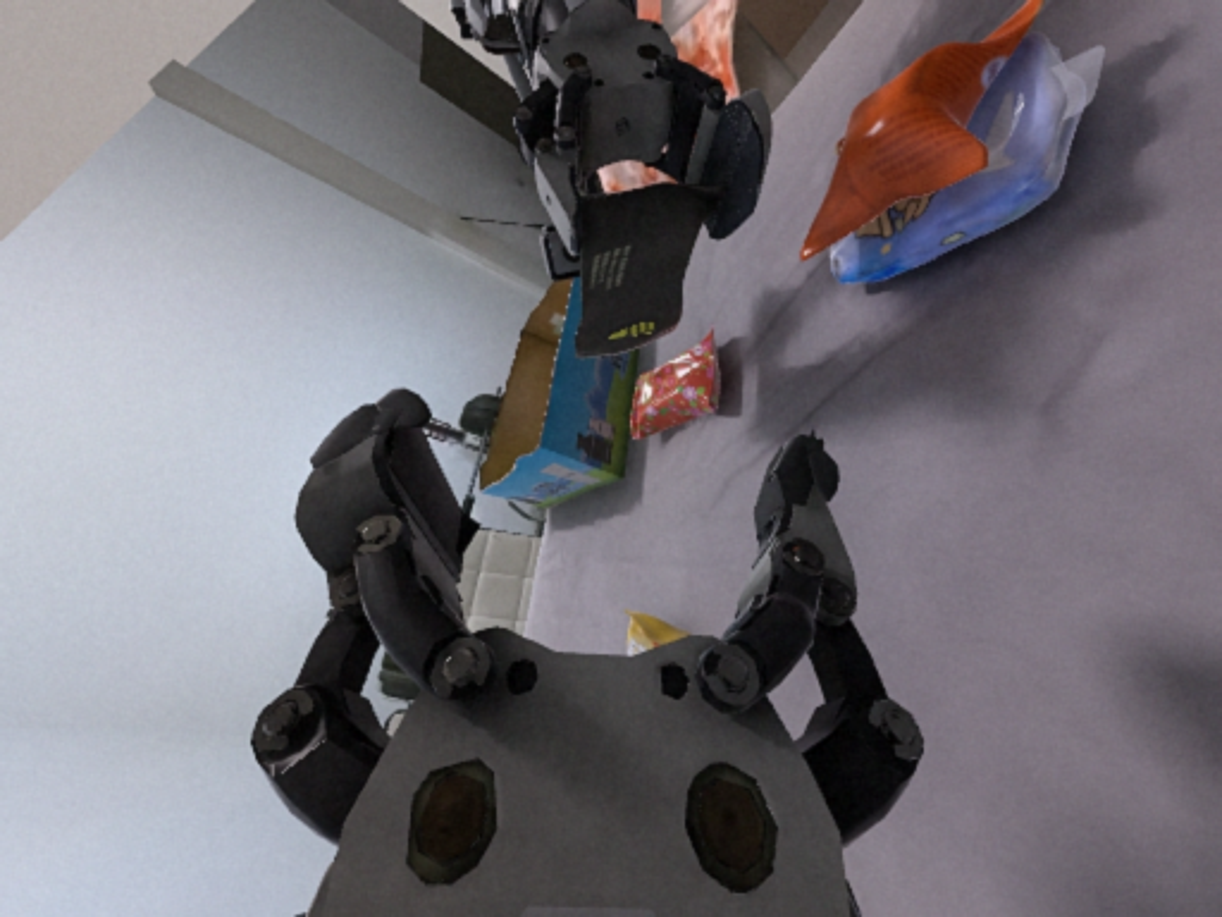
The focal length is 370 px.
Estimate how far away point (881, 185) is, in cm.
18.4
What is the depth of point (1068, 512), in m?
0.139
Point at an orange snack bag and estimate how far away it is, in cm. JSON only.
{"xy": [924, 158], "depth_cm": 16.3}
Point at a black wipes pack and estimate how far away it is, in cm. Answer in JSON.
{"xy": [621, 237], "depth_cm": 19.8}
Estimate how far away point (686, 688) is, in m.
0.063
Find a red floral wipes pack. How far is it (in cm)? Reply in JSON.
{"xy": [671, 399], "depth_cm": 34.4}
